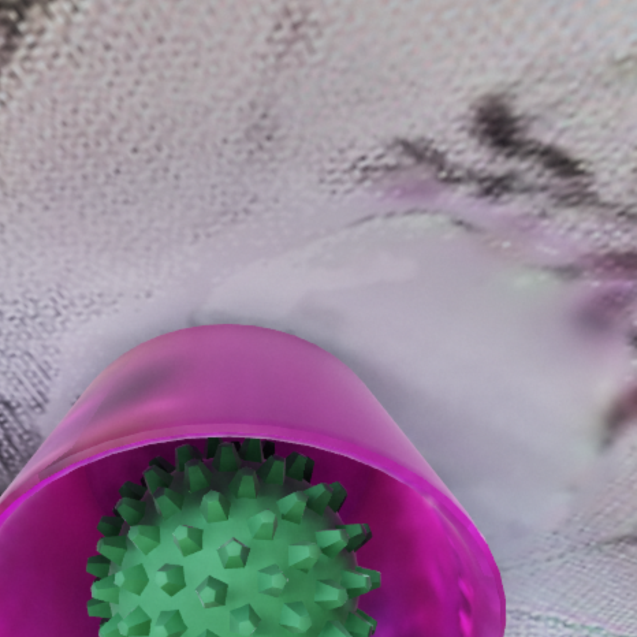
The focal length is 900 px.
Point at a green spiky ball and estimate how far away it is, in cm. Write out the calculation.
Location: (223, 606)
Endpoints: (91, 587), (379, 587)
Span in pixels = 379 - 91 = 288 px
Physical span ≈ 3.4 cm
Depth = focal length · physical span / span in pixels = 900 · 3.4 / 288 = 10.6 cm
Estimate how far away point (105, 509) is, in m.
0.13
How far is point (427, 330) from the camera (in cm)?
11.2
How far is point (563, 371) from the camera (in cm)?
11.3
